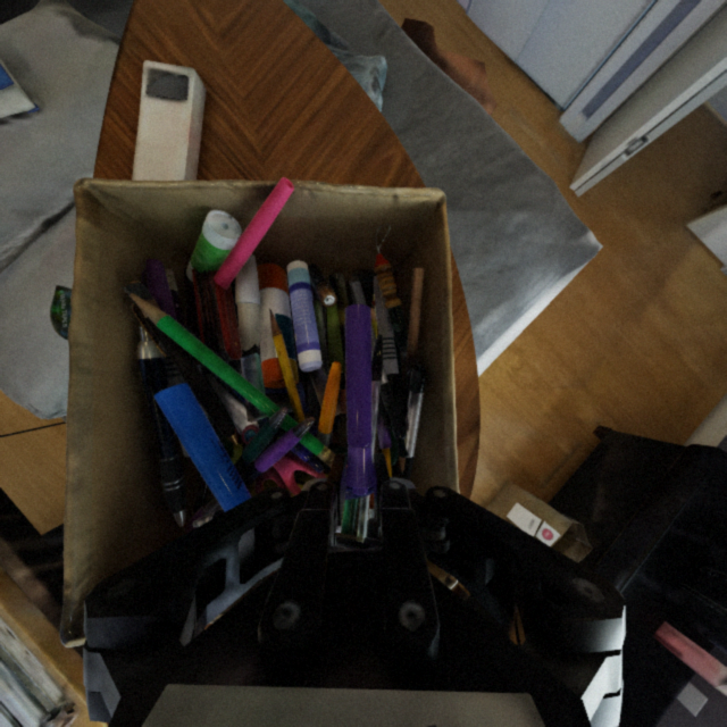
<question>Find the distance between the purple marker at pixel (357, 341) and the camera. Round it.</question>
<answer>6 inches</answer>
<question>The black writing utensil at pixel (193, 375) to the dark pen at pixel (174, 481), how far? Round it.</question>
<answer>3 inches</answer>
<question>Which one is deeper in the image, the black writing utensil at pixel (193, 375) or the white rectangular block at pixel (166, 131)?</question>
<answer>the white rectangular block</answer>
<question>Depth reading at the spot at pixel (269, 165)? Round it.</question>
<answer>9 inches</answer>
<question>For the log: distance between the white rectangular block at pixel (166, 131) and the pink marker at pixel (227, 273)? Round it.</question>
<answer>7 inches</answer>
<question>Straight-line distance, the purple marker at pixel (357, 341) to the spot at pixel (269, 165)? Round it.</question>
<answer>9 inches</answer>
